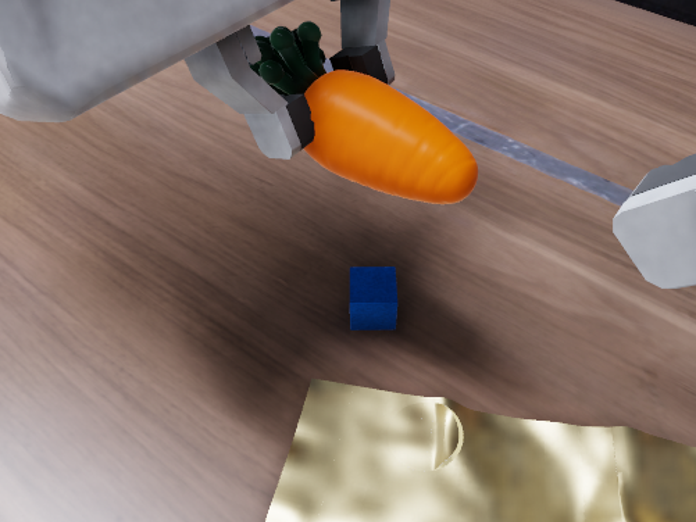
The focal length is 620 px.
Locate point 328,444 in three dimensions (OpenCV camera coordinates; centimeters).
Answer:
(-0.9, 8.7, 29.5)

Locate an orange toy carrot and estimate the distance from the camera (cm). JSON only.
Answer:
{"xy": [349, 108], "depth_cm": 21.0}

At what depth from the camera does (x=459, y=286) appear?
0.358 metres

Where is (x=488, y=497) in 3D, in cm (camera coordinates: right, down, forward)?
(6.2, 10.4, 27.2)

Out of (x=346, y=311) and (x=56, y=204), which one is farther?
(x=56, y=204)

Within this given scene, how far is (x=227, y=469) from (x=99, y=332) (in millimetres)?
110

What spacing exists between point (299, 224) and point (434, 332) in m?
0.115

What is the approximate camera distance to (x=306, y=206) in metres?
0.404

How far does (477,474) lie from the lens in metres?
0.278

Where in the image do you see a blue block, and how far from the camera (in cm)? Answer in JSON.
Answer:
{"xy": [374, 289], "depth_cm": 32.6}

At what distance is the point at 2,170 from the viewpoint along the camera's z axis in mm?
430

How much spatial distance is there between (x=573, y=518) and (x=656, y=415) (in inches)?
2.87

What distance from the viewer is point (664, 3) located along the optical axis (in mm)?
592

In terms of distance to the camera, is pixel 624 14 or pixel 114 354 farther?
pixel 624 14

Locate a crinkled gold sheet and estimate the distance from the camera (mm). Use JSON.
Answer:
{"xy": [410, 440], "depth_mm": 292}

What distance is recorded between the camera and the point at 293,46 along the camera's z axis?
0.740 ft

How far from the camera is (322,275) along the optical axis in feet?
1.199

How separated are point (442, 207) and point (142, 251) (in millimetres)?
189

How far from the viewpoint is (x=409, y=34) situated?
0.549 m

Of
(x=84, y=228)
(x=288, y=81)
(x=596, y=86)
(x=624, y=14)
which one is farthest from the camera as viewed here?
(x=624, y=14)
